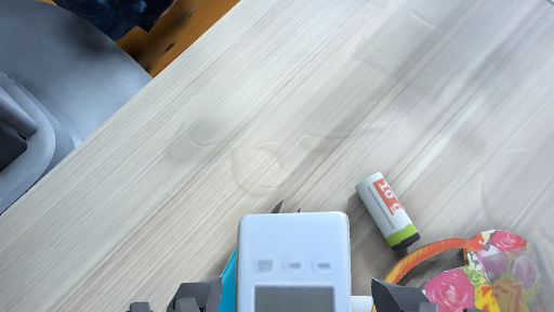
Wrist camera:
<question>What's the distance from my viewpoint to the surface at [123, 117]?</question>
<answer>286 millimetres</answer>
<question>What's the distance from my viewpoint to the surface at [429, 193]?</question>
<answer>275 millimetres</answer>
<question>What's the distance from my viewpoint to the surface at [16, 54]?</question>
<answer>802 millimetres</answer>
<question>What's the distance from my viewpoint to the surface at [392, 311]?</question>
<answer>183 millimetres</answer>
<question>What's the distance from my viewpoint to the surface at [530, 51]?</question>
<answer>301 millimetres</answer>
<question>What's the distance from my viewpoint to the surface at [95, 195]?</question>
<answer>272 millimetres</answer>
